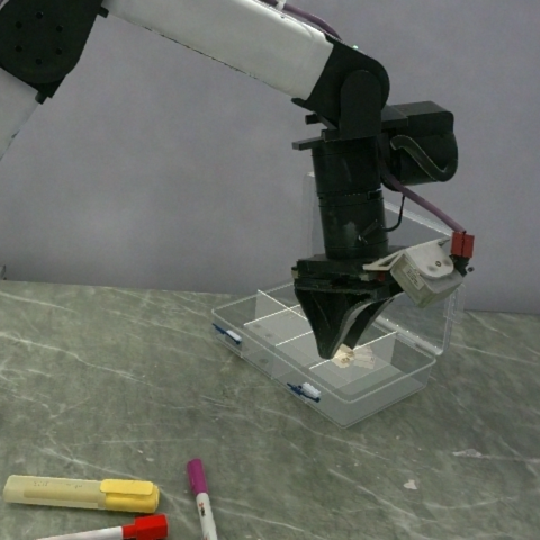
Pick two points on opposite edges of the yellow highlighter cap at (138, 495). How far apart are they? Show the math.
Actual span ≈ 4.1 cm
Opposite edges: (106, 494), (158, 497)
Apparent span = √((158 - 106)² + (497 - 494)²) = 52 px
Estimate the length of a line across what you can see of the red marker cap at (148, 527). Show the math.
Actual span ≈ 3.3 cm
Opposite edges: (122, 532), (167, 525)
Apparent span = √((167 - 122)² + (532 - 525)²) = 46 px
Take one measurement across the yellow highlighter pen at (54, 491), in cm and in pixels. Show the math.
Actual span ≈ 7.8 cm
Opposite edges: (4, 488), (105, 495)
Apparent span = √((105 - 4)² + (495 - 488)²) = 101 px
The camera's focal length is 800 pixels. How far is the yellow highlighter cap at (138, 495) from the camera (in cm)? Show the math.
Distance from the camera = focal length × actual span / apparent span = 800 × 4.1 / 52 = 63.1 cm
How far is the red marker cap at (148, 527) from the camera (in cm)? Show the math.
Distance from the camera = focal length × actual span / apparent span = 800 × 3.3 / 46 = 57.4 cm
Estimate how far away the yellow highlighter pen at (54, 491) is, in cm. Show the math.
Distance from the camera = focal length × actual span / apparent span = 800 × 7.8 / 101 = 61.8 cm
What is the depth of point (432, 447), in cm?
72.5
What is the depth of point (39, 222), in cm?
95.9
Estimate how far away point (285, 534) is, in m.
0.61
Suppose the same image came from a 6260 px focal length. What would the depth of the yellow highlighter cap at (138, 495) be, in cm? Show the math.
Distance from the camera = focal length × actual span / apparent span = 6260 × 4.1 / 52 = 493.6 cm
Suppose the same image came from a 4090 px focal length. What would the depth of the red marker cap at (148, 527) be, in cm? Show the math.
Distance from the camera = focal length × actual span / apparent span = 4090 × 3.3 / 46 = 293.4 cm
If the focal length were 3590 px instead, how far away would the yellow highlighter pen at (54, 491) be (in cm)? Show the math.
Distance from the camera = focal length × actual span / apparent span = 3590 × 7.8 / 101 = 277.2 cm
